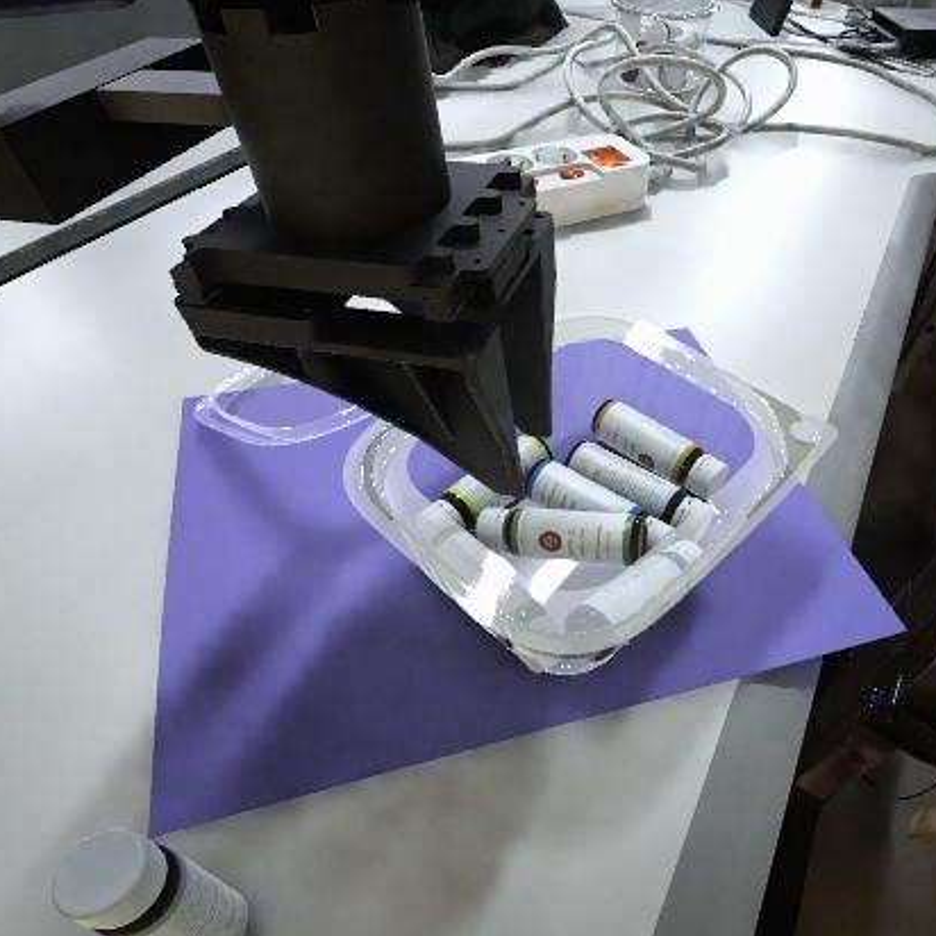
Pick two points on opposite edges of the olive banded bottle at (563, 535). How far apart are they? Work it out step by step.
True size ≈ 6.6 cm
Edge pixels: (504, 531), (646, 542)
Size in the image = sqrt((646 - 504)^2 + (542 - 531)^2) = 142 px
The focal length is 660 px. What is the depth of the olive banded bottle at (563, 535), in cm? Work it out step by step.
Distance = focal length * true size / size in the image = 660 * 6.6 / 142 = 30.7 cm
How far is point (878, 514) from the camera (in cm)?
135.4
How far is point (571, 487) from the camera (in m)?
0.327
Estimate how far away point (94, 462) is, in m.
0.364
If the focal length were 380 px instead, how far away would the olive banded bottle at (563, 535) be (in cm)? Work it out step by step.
Distance = focal length * true size / size in the image = 380 * 6.6 / 142 = 17.7 cm
